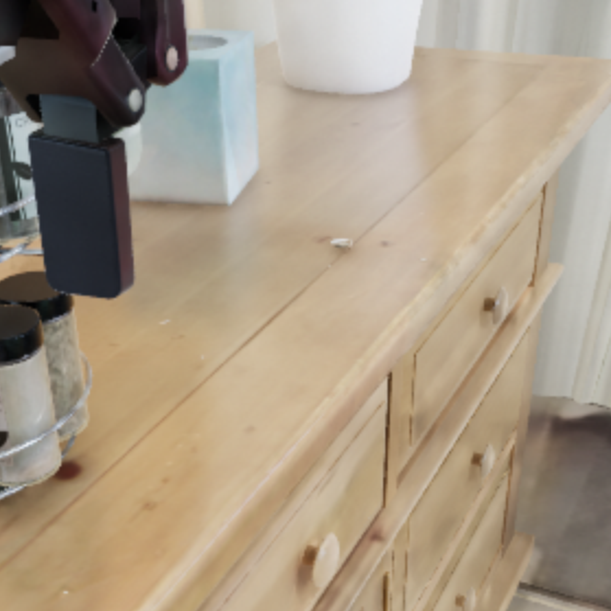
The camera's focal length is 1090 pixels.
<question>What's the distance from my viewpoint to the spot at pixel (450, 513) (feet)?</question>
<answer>about 4.2 feet</answer>
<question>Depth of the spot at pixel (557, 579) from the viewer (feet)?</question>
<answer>about 6.0 feet</answer>
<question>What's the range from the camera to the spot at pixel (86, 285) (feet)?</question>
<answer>about 0.8 feet</answer>
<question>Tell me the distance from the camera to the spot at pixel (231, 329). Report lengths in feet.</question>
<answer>about 2.6 feet</answer>
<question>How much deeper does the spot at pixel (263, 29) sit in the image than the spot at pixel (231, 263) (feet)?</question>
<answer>about 2.5 feet</answer>
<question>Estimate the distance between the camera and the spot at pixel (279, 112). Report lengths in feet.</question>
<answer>about 4.2 feet</answer>
